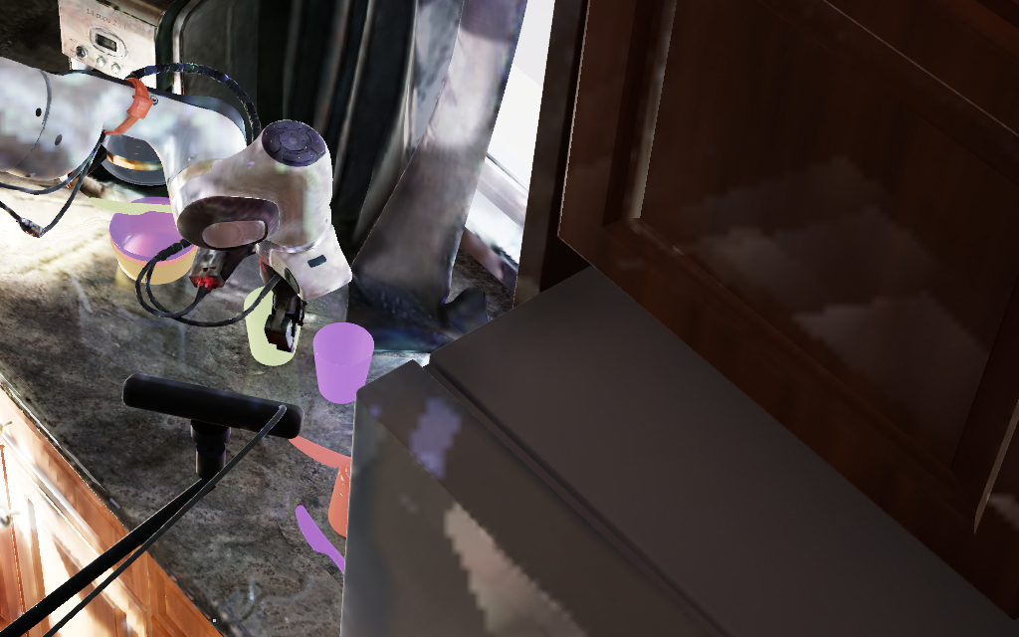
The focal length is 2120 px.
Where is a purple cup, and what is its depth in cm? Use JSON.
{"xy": [336, 368], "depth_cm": 263.0}
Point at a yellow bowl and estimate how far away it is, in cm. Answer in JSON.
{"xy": [175, 271], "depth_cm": 279.4}
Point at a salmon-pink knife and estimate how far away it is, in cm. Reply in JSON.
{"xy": [327, 459], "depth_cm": 251.1}
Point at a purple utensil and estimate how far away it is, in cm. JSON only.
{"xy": [326, 548], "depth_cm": 252.0}
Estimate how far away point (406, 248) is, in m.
2.725
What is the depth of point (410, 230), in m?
2.708
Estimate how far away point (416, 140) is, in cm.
269.1
